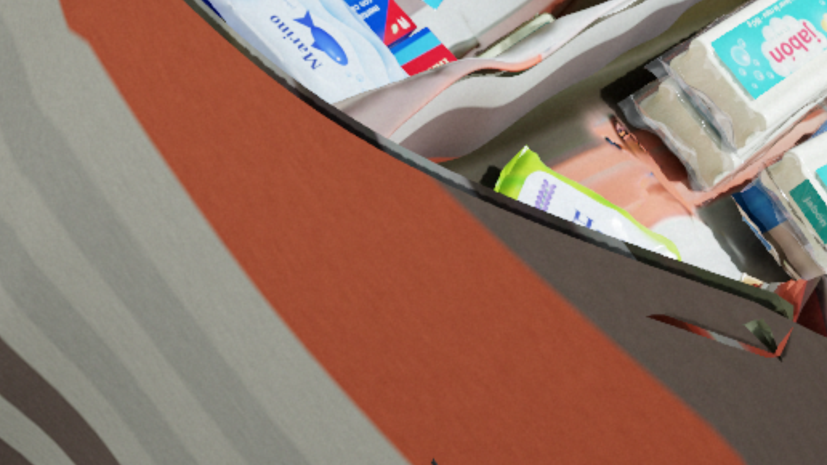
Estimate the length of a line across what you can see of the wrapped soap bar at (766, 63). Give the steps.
Real size: about 5.9 cm
Opposite edges: (729, 14), (801, 109)
Apparent size = sqrt((801 - 729)^2 + (109 - 14)^2) = 119 px
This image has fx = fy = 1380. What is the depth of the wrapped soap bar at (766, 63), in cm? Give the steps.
Depth = focal length * real size / apparent size = 1380 * 5.9 / 119 = 68.4 cm
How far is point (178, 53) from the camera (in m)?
0.305
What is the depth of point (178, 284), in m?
0.311
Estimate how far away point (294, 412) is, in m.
0.297
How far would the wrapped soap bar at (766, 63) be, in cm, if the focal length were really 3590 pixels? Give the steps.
Depth = focal length * real size / apparent size = 3590 * 5.9 / 119 = 178.0 cm
